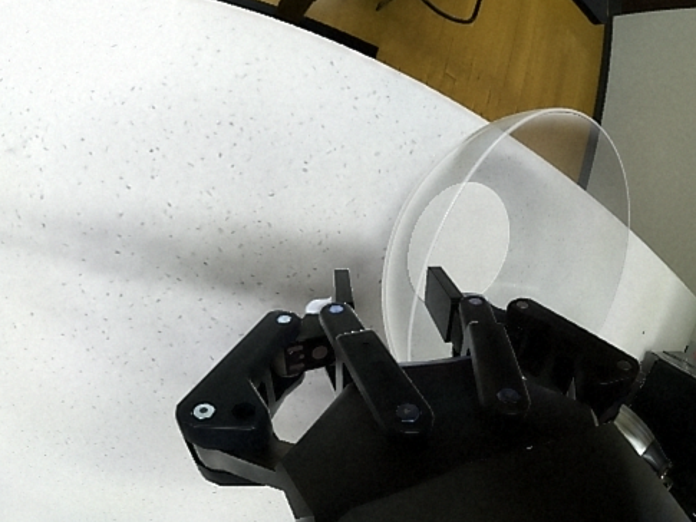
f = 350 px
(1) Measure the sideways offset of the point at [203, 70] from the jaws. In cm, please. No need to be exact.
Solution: 10 left
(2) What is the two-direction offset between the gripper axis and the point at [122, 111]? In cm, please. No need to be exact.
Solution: 14 left, 9 up
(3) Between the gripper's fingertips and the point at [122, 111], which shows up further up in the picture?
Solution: The point at [122, 111]
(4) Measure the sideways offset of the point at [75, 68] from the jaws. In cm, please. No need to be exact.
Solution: 17 left
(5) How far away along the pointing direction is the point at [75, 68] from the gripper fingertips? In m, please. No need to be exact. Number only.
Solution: 0.01
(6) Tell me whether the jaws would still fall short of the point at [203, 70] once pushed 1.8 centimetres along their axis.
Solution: Yes
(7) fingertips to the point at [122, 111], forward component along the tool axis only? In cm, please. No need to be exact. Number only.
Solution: 2
